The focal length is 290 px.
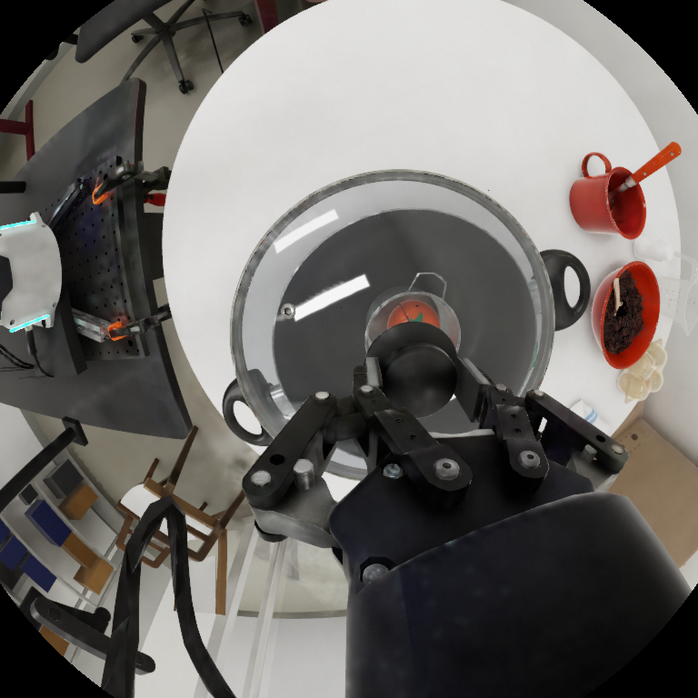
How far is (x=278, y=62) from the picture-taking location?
0.225 metres

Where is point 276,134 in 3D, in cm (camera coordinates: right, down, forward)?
(-8.4, -24.8, 26.4)

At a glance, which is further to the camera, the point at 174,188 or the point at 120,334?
the point at 120,334

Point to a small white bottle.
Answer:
[652, 251]

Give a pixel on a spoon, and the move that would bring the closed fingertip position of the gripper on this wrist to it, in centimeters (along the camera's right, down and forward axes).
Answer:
[626, 184], offset (30.2, -21.4, 2.8)

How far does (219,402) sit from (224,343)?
9.4 cm

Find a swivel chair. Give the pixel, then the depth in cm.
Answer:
(184, 84), 70.2 cm

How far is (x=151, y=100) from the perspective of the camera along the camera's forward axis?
75.3cm

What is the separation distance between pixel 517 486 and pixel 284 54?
0.452 metres

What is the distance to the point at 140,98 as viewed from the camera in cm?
22.5

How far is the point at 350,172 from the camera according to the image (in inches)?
11.08

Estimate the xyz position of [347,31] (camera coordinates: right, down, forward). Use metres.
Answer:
(-0.002, -0.401, 0.206)

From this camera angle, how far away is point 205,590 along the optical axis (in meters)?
0.857

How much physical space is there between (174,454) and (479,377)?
1788 mm

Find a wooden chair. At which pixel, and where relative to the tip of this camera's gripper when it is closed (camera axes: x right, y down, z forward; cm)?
(199, 569), offset (-74.9, 103.4, 79.7)

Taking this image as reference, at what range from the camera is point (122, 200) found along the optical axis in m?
0.279

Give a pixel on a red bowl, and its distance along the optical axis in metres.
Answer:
[651,317], 0.277 metres

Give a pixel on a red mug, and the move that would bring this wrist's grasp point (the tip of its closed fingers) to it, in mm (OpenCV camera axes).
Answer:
[587, 214], offset (260, -181, 81)

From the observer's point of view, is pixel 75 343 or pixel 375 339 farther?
pixel 75 343

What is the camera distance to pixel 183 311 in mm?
340

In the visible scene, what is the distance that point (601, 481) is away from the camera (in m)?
0.066

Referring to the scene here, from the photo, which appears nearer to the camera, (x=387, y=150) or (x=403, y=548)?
(x=403, y=548)

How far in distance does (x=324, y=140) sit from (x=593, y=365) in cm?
51.1
